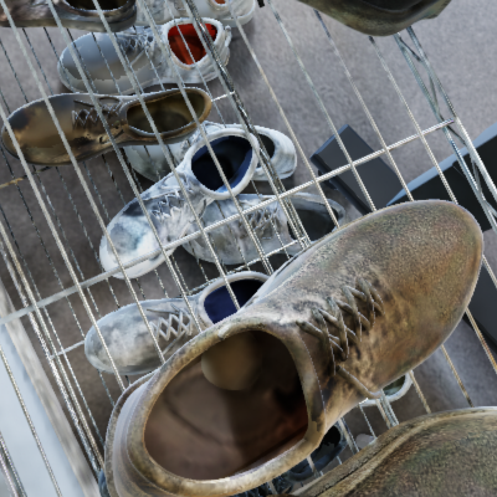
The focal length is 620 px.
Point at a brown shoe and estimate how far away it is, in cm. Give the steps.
Position in the image: (430, 265)
Endpoints: (248, 301), (340, 417)
Size in pixels = sqrt((340 - 248)^2 + (417 - 301)^2) = 148 px
True size: about 8.1 cm
Distance from the camera = focal length * true size / size in pixels = 620 * 8.1 / 148 = 33.9 cm
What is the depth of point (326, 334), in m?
0.32
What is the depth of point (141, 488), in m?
0.31
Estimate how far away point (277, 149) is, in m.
0.96
